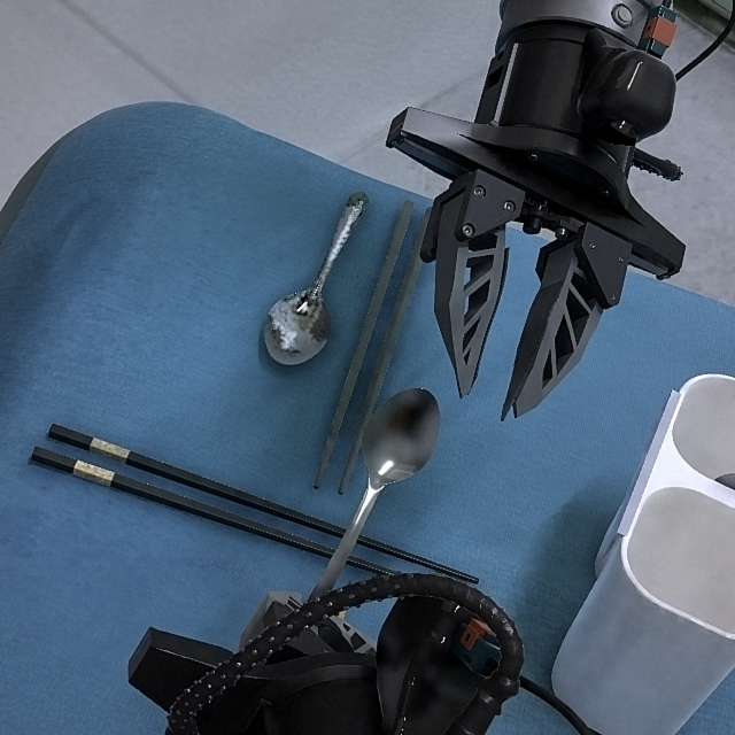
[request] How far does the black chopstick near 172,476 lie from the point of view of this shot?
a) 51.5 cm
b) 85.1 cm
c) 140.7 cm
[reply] b)
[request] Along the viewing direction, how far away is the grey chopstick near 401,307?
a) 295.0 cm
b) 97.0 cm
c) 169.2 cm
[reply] b)
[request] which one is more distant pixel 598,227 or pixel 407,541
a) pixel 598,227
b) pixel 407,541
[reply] b)
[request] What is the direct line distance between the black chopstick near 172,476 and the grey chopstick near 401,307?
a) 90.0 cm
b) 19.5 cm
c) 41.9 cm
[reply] b)
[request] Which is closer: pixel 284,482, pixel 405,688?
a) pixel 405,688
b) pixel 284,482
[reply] a)
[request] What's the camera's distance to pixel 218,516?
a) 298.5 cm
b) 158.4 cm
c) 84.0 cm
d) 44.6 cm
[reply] c)
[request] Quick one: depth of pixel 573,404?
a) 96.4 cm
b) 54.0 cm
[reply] a)
